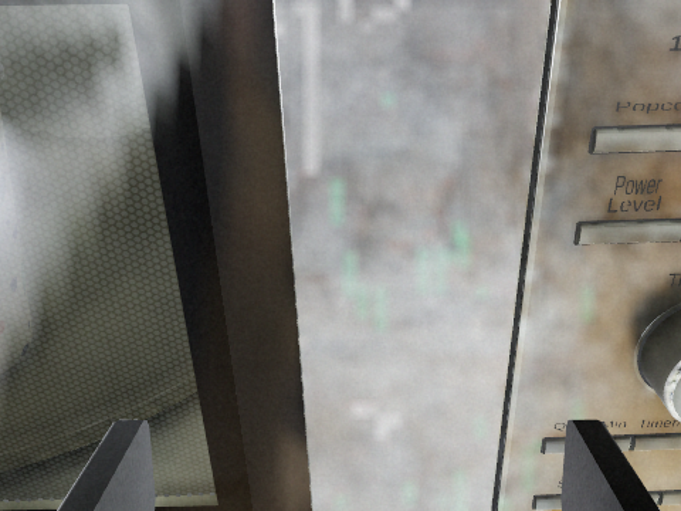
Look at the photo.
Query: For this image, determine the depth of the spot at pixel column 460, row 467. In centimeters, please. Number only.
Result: 19.0
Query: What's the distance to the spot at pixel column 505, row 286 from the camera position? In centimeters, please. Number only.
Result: 15.9
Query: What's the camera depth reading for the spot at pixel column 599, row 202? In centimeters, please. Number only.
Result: 14.8
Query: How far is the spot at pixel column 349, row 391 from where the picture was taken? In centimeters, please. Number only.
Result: 17.5
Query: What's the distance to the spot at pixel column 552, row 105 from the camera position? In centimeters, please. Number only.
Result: 13.7
